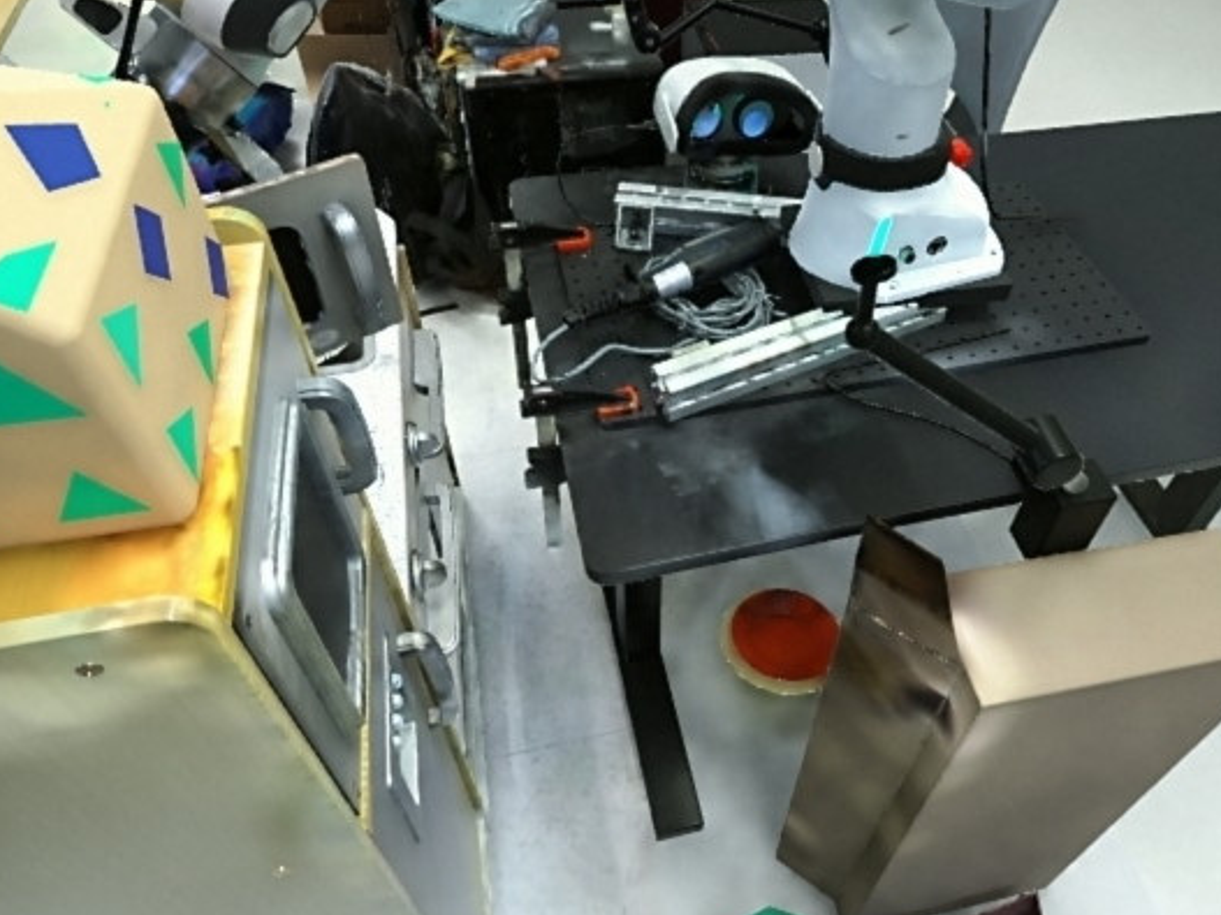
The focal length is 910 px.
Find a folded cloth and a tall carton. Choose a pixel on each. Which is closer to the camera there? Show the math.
Folded cloth: pixel (527, 35), depth ~ 178.3 cm
Tall carton: pixel (1053, 735), depth ~ 80.5 cm
Depths: 80.5 < 178.3
Closer to the camera: tall carton
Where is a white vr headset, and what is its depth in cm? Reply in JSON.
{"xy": [781, 110], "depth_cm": 110.5}
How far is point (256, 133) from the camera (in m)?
2.323
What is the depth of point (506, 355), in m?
1.944
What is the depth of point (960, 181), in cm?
90.5
